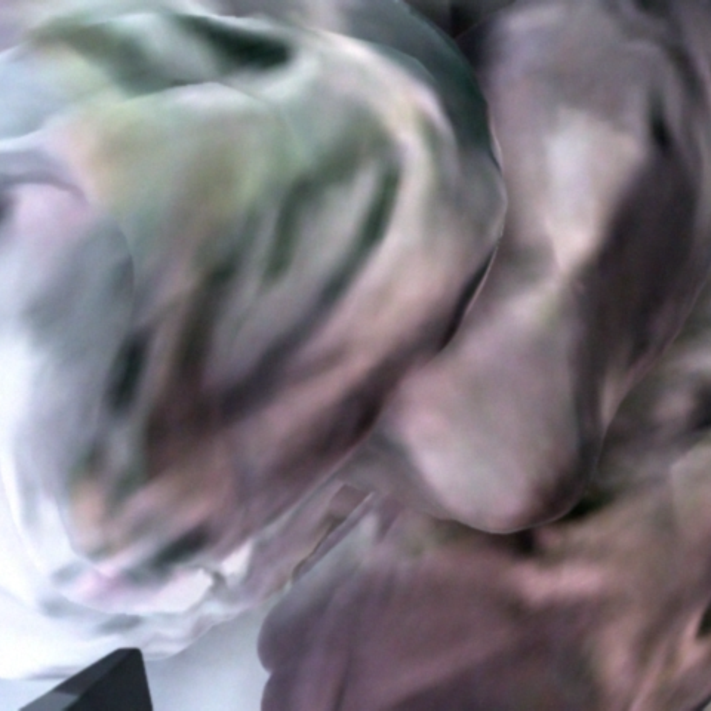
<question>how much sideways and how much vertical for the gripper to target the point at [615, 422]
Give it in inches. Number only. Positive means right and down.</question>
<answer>+0.8, -1.3</answer>
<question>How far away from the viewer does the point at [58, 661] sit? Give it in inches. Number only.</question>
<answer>4.9</answer>
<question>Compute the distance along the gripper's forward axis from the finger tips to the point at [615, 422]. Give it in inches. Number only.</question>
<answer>0.4</answer>
